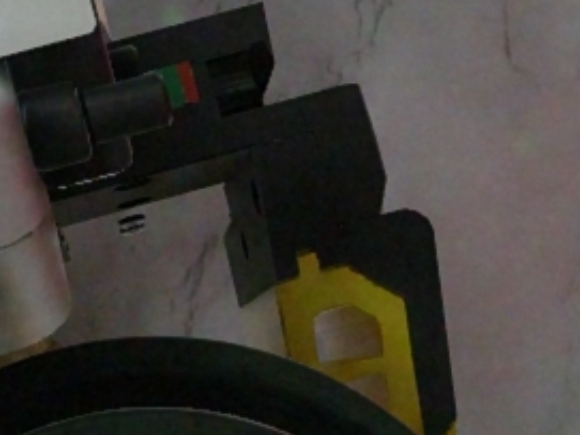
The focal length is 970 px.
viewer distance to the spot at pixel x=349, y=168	147 mm
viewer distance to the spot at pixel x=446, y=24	288 mm
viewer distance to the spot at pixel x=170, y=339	111 mm
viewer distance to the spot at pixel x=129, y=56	108 mm
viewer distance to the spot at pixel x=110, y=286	254 mm
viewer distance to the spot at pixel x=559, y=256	270 mm
